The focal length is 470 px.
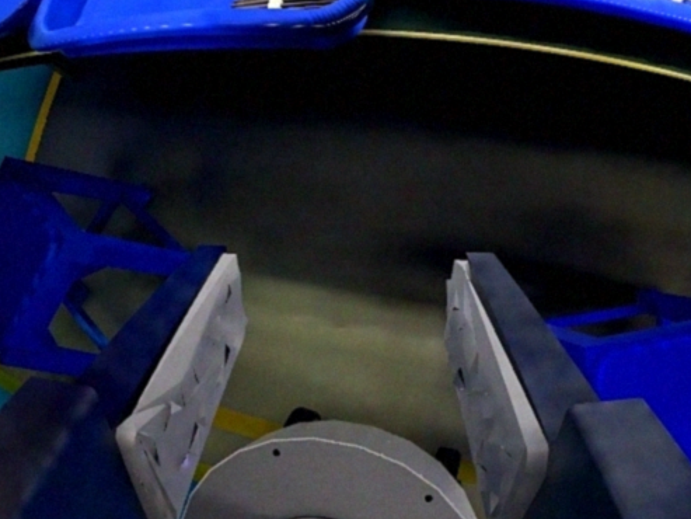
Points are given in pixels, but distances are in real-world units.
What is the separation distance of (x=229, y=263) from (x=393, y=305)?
971 mm

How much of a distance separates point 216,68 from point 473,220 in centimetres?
81.4

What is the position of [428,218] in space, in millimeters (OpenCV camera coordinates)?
(184, -92, 1034)

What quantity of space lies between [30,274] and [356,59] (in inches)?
35.30

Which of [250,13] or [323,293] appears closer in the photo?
[250,13]

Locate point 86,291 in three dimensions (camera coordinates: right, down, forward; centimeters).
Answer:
(-73.7, 9.3, 120.0)

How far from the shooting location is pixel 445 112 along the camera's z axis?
3.473 feet

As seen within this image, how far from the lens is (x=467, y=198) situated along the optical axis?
1.021m

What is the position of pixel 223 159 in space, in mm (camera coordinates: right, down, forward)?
(-315, -255, 1165)

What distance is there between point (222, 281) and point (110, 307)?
1294 millimetres

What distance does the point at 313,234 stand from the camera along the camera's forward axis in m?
1.085

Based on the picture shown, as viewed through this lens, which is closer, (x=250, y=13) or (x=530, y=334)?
(x=530, y=334)

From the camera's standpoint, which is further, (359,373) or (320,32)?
(359,373)

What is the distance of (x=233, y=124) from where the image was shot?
1.174 m

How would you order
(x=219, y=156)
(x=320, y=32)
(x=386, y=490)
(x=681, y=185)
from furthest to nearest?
1. (x=219, y=156)
2. (x=681, y=185)
3. (x=386, y=490)
4. (x=320, y=32)

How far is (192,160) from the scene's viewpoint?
1.185 m

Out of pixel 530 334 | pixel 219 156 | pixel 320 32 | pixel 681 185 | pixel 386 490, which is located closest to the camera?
pixel 530 334

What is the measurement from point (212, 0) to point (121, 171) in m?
1.073

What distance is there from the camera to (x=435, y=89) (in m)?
1.072

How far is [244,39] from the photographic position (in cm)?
28.6

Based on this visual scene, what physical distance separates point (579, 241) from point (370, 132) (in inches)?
21.55

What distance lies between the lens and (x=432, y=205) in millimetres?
1036

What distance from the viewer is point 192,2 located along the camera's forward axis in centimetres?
31.7
